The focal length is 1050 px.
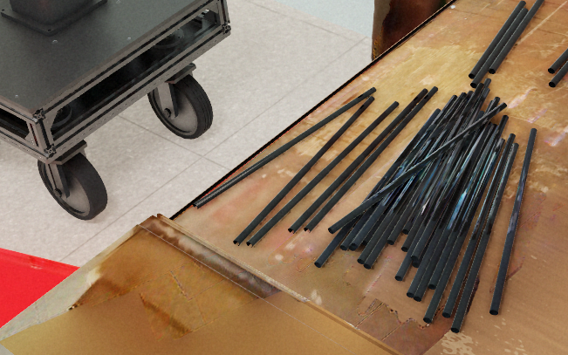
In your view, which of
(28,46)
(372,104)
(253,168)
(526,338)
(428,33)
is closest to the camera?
(526,338)

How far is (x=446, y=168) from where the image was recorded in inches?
56.85

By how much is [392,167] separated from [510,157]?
0.164 m

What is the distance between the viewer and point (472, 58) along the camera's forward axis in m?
1.656

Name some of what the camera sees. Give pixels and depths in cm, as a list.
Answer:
- thin black tube (286, 147): 152.3 cm

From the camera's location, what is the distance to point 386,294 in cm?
129.4

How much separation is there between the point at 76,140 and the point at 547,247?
1159mm

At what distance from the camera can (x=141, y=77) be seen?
2.279 metres

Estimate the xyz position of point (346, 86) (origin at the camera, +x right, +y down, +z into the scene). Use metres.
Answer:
(0.098, -0.141, 1.633)

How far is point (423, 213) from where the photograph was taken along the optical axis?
1383 millimetres

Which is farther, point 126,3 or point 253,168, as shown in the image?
point 126,3

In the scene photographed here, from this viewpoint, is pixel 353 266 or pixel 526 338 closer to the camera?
pixel 526 338

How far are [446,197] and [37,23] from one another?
1214 mm

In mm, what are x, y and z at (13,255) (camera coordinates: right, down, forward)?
(-456, 131, 1776)

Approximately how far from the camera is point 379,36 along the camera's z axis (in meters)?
2.303

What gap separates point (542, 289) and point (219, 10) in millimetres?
1309

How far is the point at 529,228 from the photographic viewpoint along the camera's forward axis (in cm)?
135.6

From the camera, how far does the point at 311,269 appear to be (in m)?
1.340
